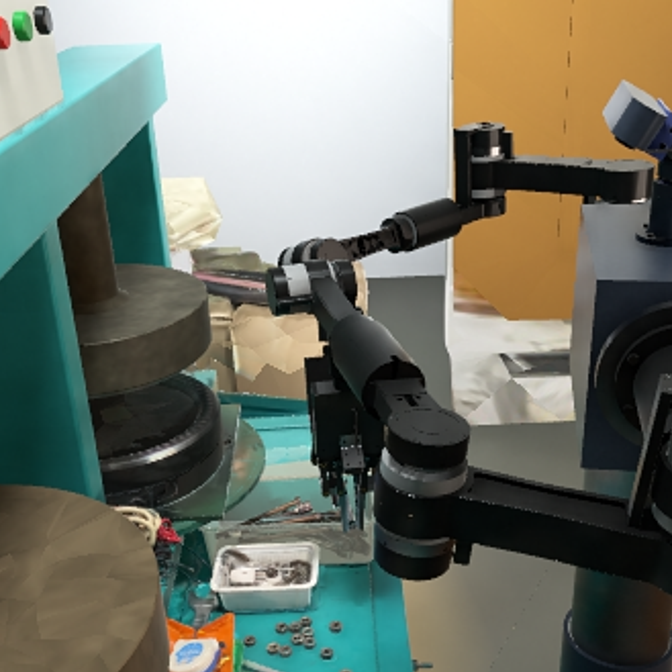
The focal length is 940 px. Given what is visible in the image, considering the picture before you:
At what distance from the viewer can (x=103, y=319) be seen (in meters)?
1.343

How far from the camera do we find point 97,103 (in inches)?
47.47

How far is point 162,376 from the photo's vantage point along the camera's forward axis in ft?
4.357

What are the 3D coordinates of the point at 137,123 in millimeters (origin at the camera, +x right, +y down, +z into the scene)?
(-302, -323, 1457)

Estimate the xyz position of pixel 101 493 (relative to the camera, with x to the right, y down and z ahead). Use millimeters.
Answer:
(-293, 197, 1163)

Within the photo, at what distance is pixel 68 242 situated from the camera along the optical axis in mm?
1338

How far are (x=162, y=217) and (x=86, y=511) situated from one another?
37.75 inches

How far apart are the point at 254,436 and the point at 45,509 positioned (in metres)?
0.697

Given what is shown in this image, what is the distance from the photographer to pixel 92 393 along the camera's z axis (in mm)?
1287

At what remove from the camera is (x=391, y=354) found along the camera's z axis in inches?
35.73

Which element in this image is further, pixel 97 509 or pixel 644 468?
pixel 97 509

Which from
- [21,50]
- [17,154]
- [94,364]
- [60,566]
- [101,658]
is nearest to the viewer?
[101,658]

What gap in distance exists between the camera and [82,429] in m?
1.095

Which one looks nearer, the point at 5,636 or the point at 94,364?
the point at 5,636

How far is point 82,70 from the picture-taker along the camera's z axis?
1364mm

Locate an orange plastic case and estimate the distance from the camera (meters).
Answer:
(219, 630), 1.287 meters

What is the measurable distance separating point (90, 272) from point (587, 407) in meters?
0.734

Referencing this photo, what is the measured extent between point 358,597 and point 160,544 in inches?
12.20
